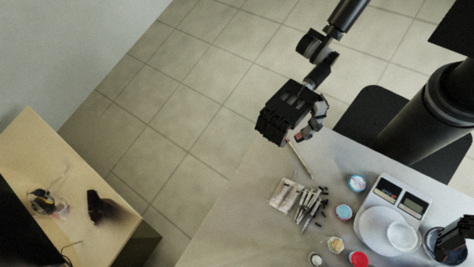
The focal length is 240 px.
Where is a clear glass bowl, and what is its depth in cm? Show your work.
Pixel: (410, 236)
Opposite edges: (396, 248), (412, 224)
Apparent size = sqrt((412 - 396)^2 + (248 - 224)^2) = 29 px
True size: about 8.1 cm
Distance = focal length * true size / apparent size = 240 * 8.1 / 29 = 67.0 cm
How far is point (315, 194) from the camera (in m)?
0.821
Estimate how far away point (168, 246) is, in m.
1.605
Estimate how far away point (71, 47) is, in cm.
192.9
